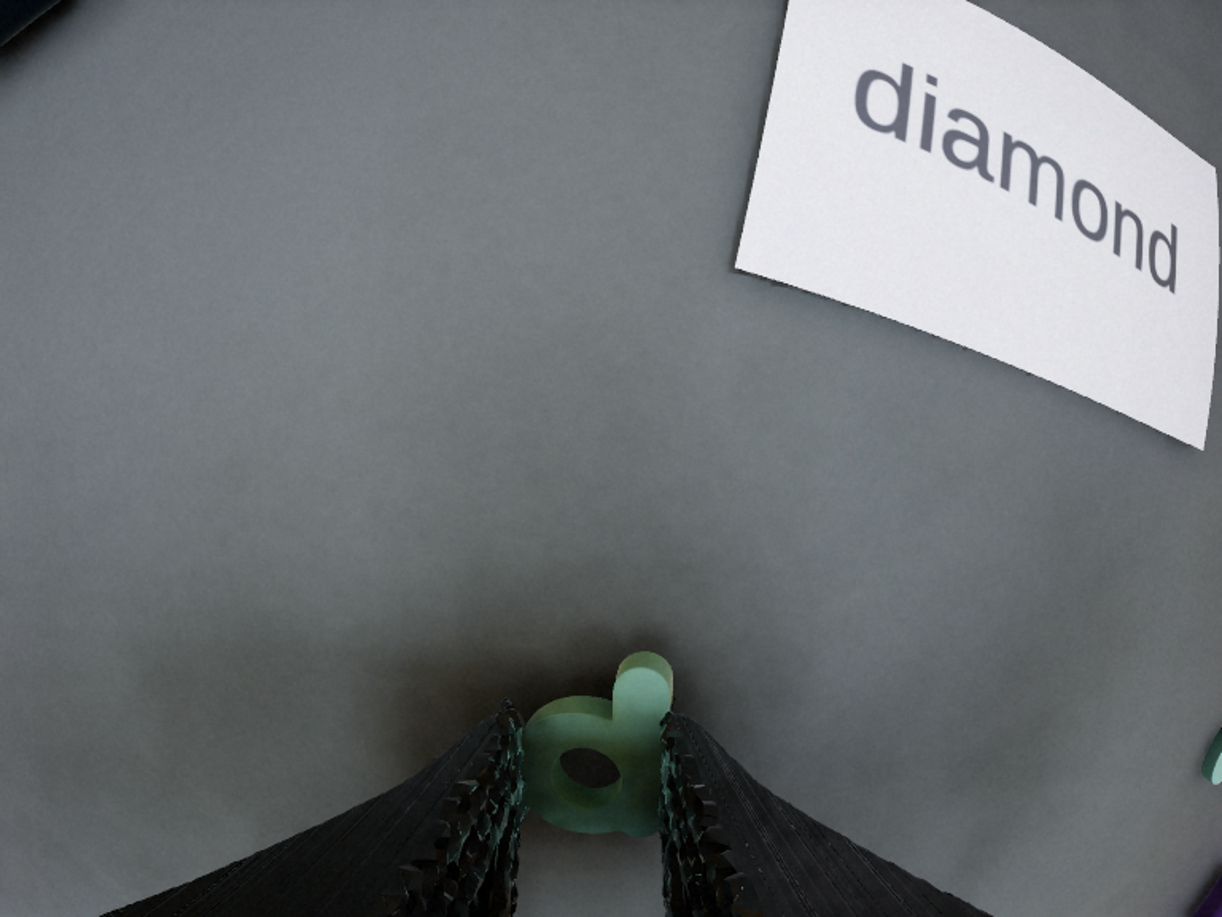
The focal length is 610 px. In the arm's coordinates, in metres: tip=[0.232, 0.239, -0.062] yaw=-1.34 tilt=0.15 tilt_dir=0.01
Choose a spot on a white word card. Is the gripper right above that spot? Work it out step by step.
White word card: at (933, 150)
Going straight down, the gripper lands at: (591, 700)
Offset right in the image ~ 0.065 m
Offset up in the image ~ 0.103 m
Image right, in the arm's axes = (cos(yaw), sin(yaw)) = (cos(-1.34), sin(-1.34)) = (0.229, -0.973)
Image up, in the arm's axes = (-sin(yaw), cos(yaw)) = (0.973, 0.229)
Move = offset right * image right + offset up * image up = 0.065 * (0.229, -0.973) + 0.103 * (0.973, 0.229) = (0.115, -0.040) m
Goal = tip + move = (0.232, 0.239) + (0.115, -0.040) = (0.347, 0.199) m
Distance to move = sqrt(0.115**2 + (-0.040)**2) = 0.122 m
Lined up (within 0.02 m)? 0.122 >= 0.02, so no
